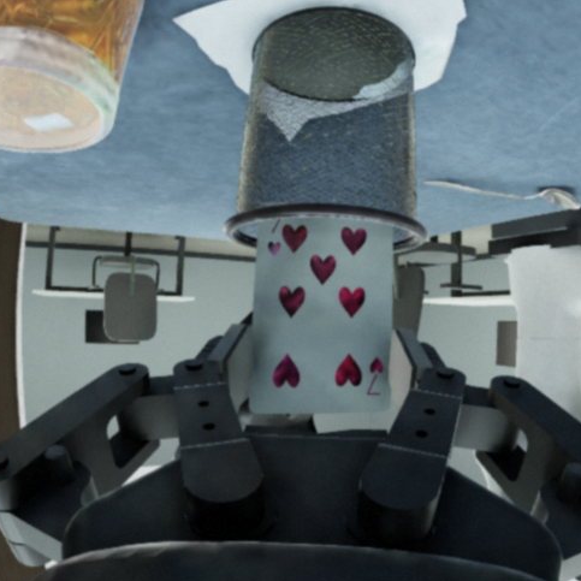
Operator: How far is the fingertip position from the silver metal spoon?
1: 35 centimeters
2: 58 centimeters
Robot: 1
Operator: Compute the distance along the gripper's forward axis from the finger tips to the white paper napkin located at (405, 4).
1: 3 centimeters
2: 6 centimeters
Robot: 1
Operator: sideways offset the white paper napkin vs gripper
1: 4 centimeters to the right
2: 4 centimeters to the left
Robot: 1
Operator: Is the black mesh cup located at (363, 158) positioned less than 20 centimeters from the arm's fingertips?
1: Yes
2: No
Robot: 1
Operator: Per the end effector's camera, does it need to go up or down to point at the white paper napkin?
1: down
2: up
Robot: 2
